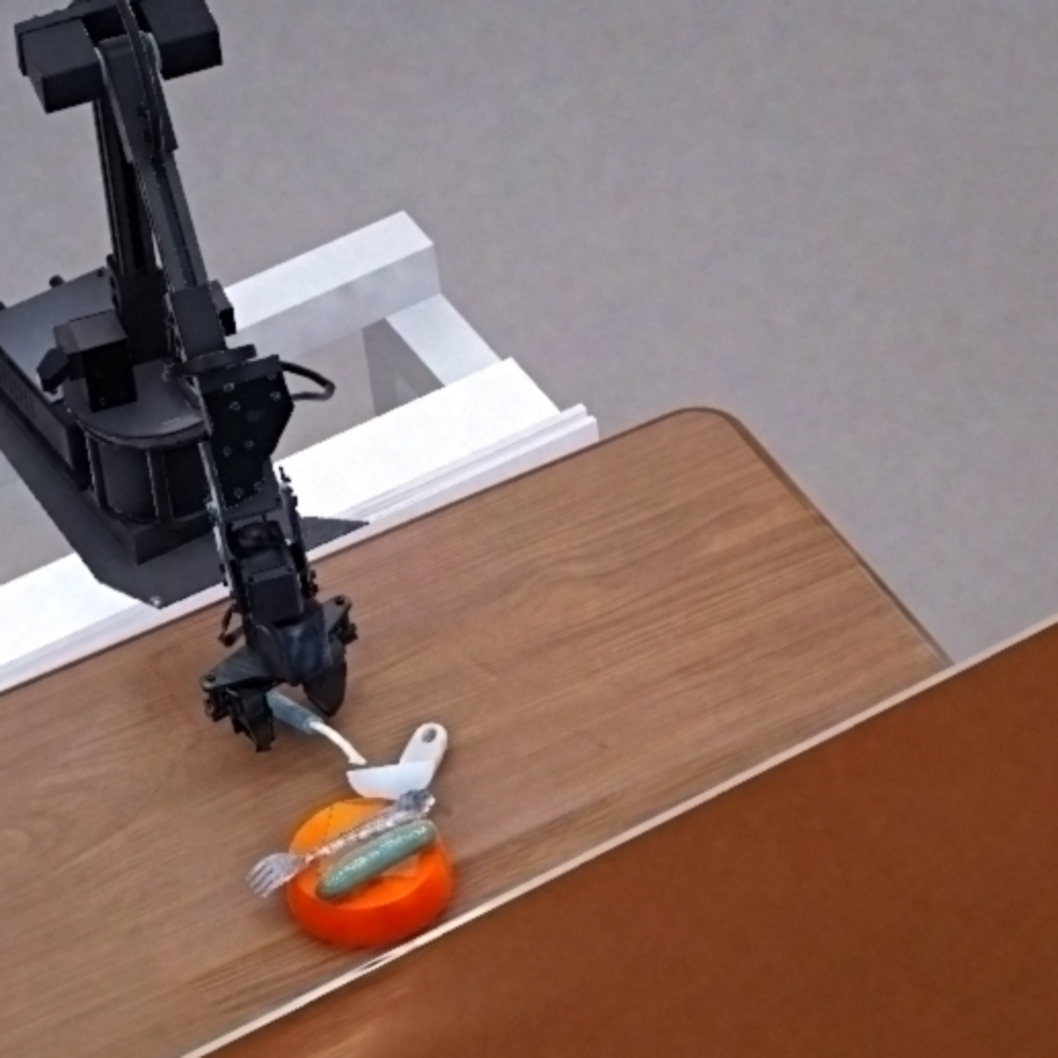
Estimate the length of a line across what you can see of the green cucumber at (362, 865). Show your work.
Actual span ≈ 7.7 cm
Edges: (314, 893), (434, 824)
Span in the image = √((434 - 314)² + (893 - 824)²) = 138 px
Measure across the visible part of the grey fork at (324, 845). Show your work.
Actual span ≈ 11.3 cm
Edges: (250, 884), (430, 792)
Span in the image = √((430 - 250)² + (884 - 792)²) = 202 px
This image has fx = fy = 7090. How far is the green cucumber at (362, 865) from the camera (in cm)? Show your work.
Depth = focal length × actual span / span in the image = 7090 × 7.7 / 138 = 395.6 cm
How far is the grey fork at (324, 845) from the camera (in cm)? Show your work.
Depth = focal length × actual span / span in the image = 7090 × 11.3 / 202 = 396.6 cm
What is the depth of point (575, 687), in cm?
400.6
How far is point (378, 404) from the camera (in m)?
4.425
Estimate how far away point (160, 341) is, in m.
4.067
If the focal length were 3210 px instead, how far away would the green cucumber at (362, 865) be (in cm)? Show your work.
Depth = focal length × actual span / span in the image = 3210 × 7.7 / 138 = 179.1 cm
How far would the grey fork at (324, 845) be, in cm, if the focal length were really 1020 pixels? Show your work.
Depth = focal length × actual span / span in the image = 1020 × 11.3 / 202 = 57.1 cm
